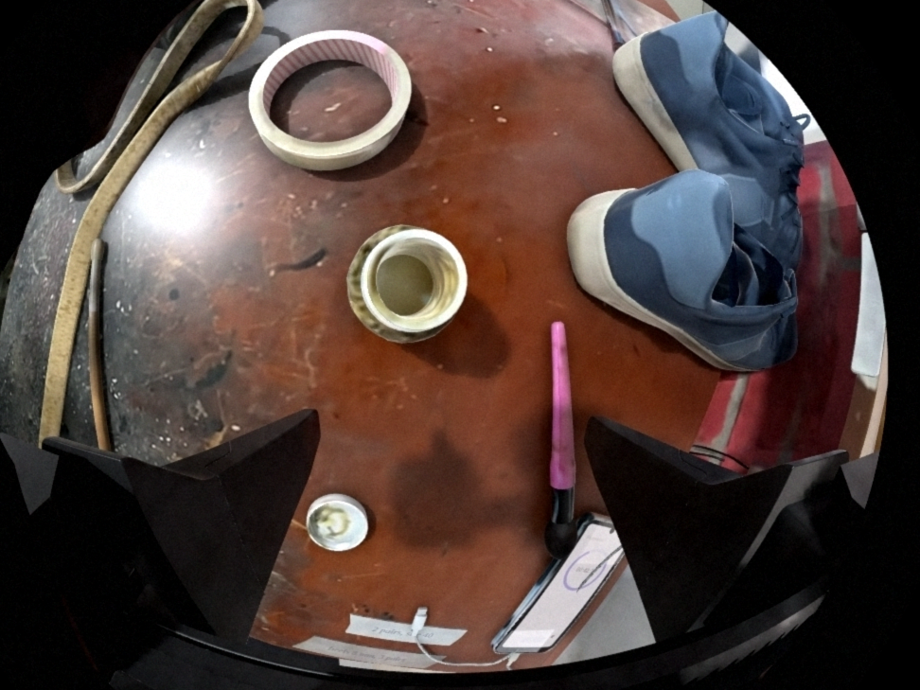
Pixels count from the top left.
1. In the image from the wrist camera, what shift lines the gripper up on the white tape roll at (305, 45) in cm?
8.4 cm left and 18.4 cm up should do it.
2. In the image from the wrist camera, what shift lines the gripper up on the paintbrush in cm?
21.7 cm left and 7.3 cm up should do it.
3. In the image from the wrist camera, what shift lines the gripper up on the white jar lid in cm?
7.5 cm left and 12.3 cm down should do it.
4. In the image from the wrist camera, what shift lines the gripper up on the blue sneaker at (659, 249) in cm?
10.7 cm right and 6.0 cm up should do it.
5. In the image from the wrist camera, what shift lines the gripper up on the long beige cord at (61, 367) in cm?
25.8 cm left and 0.3 cm up should do it.
6. In the image from the wrist camera, what shift lines the gripper up on point (37, 275) in cm?
28.7 cm left and 6.8 cm up should do it.
7. how far to strafe and how far to raise or lower to aim at point (539, 9)
(Unit: cm)
Jog 8.0 cm right and 27.0 cm up.
